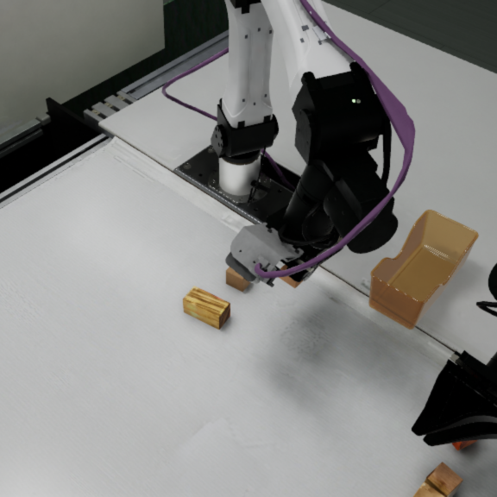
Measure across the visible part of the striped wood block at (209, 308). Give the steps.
Real span ≈ 6.7 cm
Edge pixels: (184, 296), (228, 318)
Span in the image = √((228 - 184)² + (318 - 296)²) = 49 px
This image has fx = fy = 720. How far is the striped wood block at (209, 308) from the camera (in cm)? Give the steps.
Depth = focal length × real span / span in the image = 720 × 6.7 / 49 = 98.4 cm
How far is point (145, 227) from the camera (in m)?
1.116
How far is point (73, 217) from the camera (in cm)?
113.2
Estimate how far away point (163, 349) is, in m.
0.961
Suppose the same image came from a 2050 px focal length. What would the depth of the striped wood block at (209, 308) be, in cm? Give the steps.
Depth = focal length × real span / span in the image = 2050 × 6.7 / 49 = 280.3 cm
